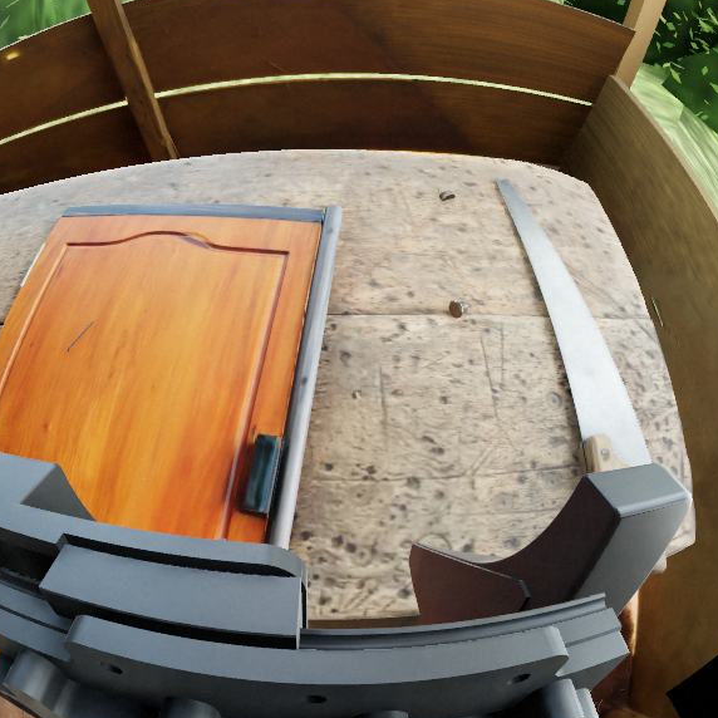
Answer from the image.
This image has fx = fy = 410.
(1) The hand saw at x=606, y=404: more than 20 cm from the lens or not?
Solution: yes
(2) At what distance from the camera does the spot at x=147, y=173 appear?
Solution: 55.1 cm
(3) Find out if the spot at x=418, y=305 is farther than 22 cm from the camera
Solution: yes
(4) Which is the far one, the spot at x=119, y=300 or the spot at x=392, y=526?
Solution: the spot at x=119, y=300
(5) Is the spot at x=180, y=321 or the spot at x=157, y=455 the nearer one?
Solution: the spot at x=157, y=455
